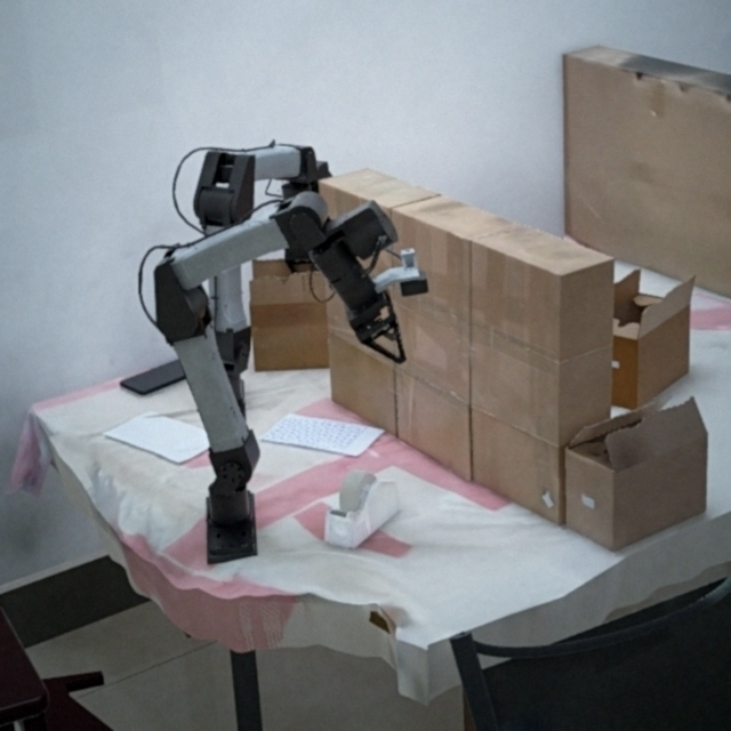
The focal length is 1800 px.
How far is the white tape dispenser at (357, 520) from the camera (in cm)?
289.9
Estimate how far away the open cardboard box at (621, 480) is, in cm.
281.3
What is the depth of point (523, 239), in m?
2.82
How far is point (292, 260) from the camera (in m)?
3.47
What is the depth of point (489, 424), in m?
2.91
